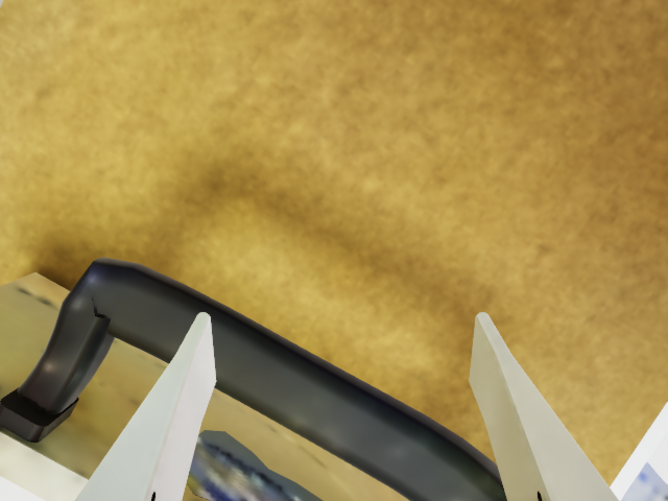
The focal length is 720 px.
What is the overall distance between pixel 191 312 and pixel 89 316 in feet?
0.137

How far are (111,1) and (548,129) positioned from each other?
26.9 centimetres

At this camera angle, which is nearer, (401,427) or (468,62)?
(401,427)

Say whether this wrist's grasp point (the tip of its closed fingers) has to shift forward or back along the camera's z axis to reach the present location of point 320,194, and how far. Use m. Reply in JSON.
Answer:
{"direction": "forward", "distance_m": 0.280}

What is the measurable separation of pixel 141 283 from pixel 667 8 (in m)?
0.330

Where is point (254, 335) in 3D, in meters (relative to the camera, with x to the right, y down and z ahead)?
(-0.033, 0.035, 0.299)

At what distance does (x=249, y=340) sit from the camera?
298 millimetres

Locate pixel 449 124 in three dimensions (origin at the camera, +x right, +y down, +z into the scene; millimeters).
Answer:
(69, -75, 429)

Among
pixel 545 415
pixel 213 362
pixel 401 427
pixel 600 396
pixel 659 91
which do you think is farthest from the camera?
pixel 600 396

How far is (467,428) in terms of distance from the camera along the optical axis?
46.4 centimetres

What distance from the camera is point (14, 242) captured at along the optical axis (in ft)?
1.484

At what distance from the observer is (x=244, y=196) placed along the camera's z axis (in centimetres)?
44.1

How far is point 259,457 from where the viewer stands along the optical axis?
0.382 m

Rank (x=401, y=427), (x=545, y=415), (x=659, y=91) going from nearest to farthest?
1. (x=545, y=415)
2. (x=401, y=427)
3. (x=659, y=91)

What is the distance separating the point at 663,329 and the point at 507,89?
178 mm

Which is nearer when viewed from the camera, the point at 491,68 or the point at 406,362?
the point at 491,68

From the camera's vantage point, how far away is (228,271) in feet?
1.478

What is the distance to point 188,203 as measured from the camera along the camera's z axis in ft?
1.455

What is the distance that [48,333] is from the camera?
1.267ft

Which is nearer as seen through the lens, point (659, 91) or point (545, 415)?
point (545, 415)

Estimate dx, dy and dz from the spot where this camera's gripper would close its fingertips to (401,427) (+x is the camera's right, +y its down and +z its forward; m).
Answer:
(0.026, 0.052, 0.136)

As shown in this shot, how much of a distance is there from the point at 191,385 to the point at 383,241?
311 mm

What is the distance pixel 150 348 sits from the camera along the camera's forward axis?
30.2 centimetres

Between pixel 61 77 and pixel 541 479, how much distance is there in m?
0.401

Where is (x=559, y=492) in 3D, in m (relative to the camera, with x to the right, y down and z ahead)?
(0.034, 0.036, 0.108)

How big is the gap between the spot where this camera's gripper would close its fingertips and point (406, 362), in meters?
0.305

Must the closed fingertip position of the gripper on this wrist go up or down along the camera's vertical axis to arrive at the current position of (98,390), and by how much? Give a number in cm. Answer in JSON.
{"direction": "down", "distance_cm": 4.9}
